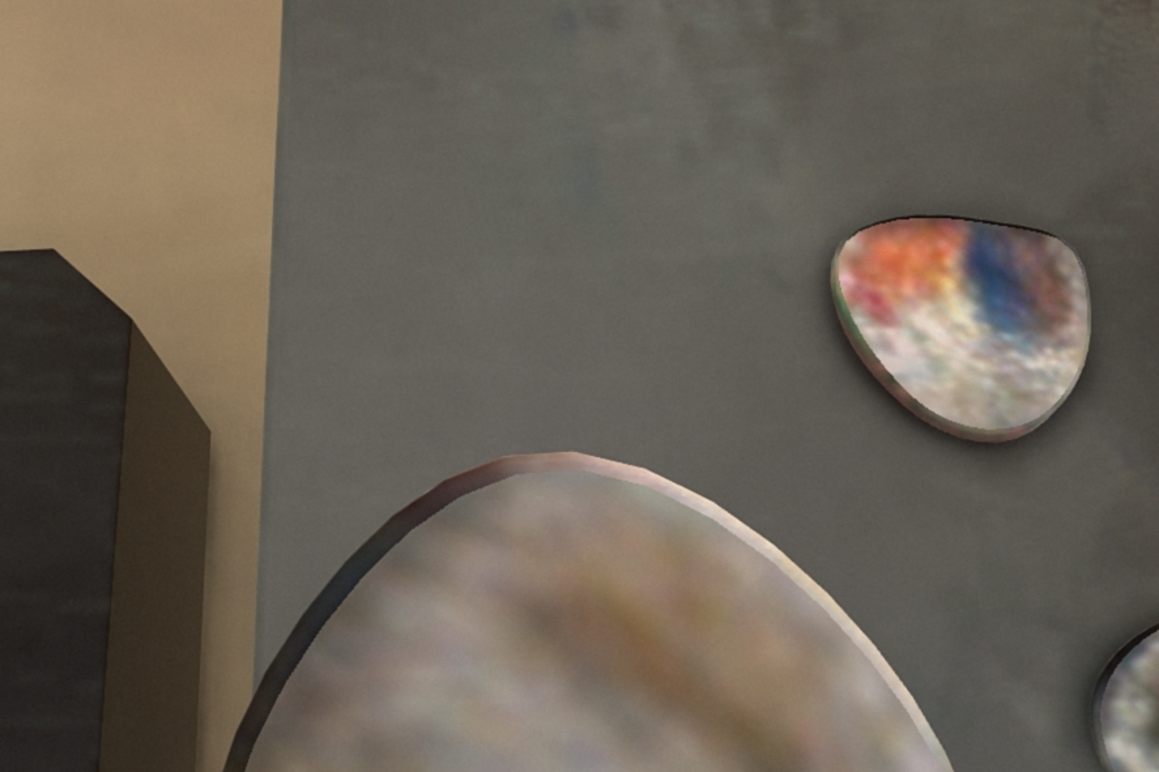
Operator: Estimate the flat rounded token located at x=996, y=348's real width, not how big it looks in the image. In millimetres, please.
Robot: about 61 millimeters
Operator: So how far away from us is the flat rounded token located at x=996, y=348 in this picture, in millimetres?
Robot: about 285 millimeters
